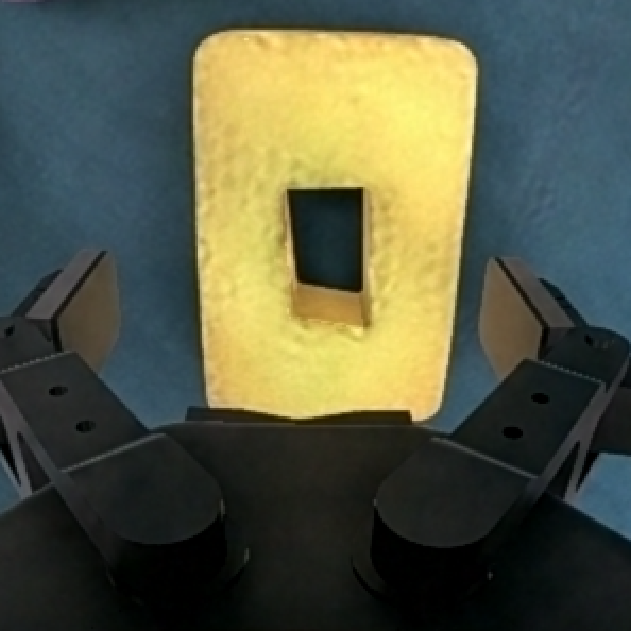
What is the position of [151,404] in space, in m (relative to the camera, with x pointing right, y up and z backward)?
(-0.057, -0.032, -0.221)

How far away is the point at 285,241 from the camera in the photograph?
16.8 cm

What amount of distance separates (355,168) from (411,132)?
16 millimetres

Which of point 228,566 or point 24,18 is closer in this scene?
point 228,566

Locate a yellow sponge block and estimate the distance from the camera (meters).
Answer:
(247, 158), 0.157 meters

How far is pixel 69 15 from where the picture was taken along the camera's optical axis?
16.2 cm

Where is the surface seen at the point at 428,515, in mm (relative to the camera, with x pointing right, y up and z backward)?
(10, -19, -59)

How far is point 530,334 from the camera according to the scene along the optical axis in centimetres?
11.7

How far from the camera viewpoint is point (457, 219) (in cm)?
16.4

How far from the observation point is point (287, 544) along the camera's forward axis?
2.60 inches

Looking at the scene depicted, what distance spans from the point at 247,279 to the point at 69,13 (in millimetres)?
93

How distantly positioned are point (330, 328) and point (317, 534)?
112 mm

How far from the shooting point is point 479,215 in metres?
0.189

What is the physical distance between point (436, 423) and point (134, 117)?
14.2cm

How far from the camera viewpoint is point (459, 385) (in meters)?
0.217

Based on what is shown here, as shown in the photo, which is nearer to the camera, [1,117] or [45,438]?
[45,438]

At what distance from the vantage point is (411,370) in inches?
7.26
